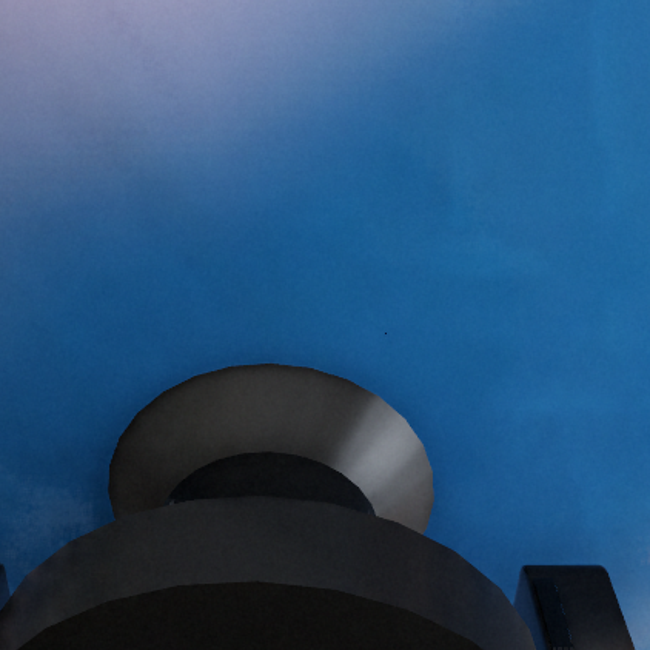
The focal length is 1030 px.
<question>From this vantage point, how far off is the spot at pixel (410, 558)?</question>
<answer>7.4 centimetres</answer>
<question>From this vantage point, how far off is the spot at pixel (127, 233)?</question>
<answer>9.3 centimetres</answer>
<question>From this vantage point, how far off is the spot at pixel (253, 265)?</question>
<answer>9.4 centimetres</answer>
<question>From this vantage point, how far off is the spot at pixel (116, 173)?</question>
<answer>9.1 centimetres</answer>
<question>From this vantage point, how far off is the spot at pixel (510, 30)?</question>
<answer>8.9 centimetres</answer>
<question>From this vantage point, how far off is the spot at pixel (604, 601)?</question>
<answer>8.7 centimetres</answer>
